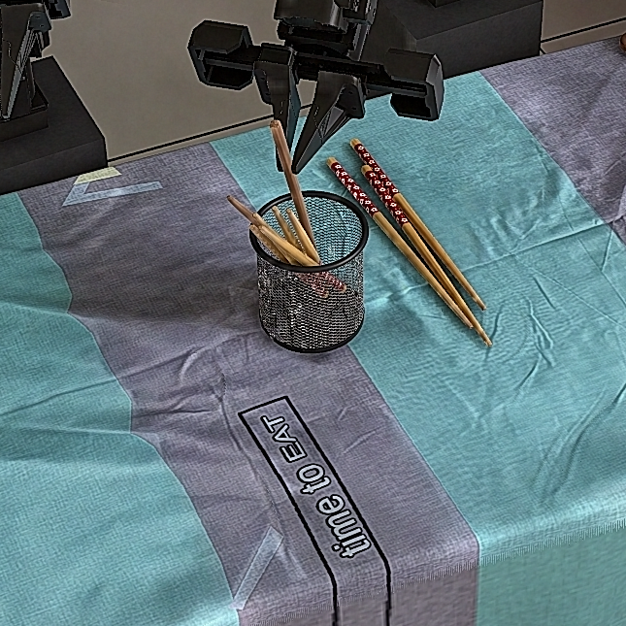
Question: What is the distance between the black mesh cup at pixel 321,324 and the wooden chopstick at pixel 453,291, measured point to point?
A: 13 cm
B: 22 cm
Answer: A

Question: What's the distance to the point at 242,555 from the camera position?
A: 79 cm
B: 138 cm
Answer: B

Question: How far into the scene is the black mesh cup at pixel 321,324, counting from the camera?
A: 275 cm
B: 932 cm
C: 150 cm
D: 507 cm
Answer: C

